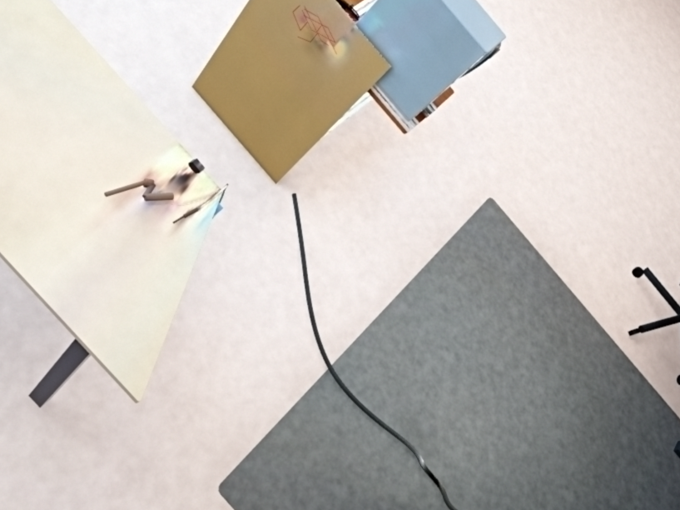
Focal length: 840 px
Q1. Does the surface at <63, 60> sit beyond the 0.98 m mark from the camera? Return a boolean.
A1. True

Q2. What's the z-distance of the surface at <309, 79> from the camera? No need to be exact.
A2. 3.0 m.

Q3. How far away does the washing machine at pixel <434, 22> sit from the point where this was shot? No need to be exact.
A3. 2.6 m.

Q4. For this image, determine the depth of the surface at <65, 45>. No need to be exact.
A4. 2.4 m.

Q5. Pick the farther one: the surface at <78, 72> or the surface at <549, 356>.
A5. The surface at <549, 356>.

